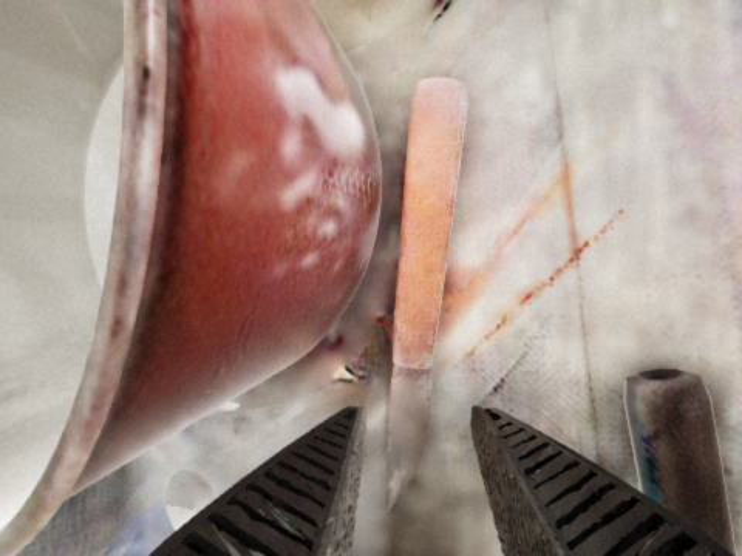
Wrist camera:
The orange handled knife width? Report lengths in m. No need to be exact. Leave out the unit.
0.02
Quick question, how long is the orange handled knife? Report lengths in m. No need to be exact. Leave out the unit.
0.17
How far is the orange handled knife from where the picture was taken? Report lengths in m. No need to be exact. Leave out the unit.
0.11
